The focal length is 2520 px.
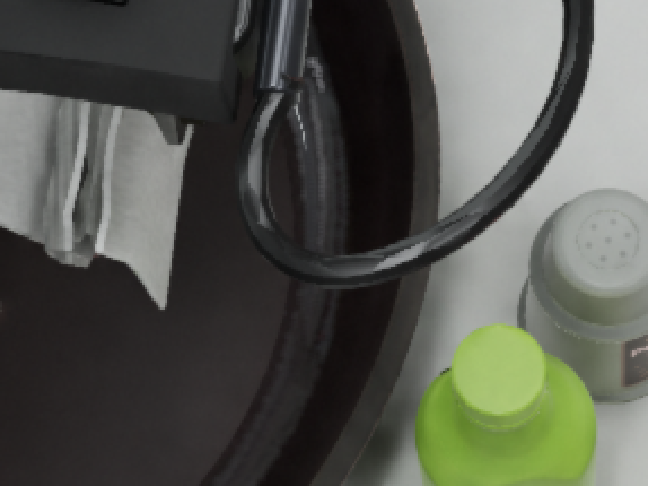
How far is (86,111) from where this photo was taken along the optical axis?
56.5cm

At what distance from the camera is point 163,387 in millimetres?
689

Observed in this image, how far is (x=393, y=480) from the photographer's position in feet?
2.23

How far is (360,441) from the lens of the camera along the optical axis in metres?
0.62

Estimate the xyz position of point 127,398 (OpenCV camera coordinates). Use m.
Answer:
(-0.053, 0.042, 0.689)

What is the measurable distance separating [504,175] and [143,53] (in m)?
0.06

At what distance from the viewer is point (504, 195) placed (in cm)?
38.0

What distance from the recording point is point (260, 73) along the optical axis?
389 millimetres

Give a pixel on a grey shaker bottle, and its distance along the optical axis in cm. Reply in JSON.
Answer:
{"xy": [613, 279], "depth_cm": 61.9}

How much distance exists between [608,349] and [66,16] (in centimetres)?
28.8

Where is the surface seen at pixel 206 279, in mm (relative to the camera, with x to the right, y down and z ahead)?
(-32, 10, 698)

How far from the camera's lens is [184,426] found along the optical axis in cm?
68.6

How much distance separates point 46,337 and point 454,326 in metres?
0.11

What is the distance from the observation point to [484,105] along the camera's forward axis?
71.0 cm
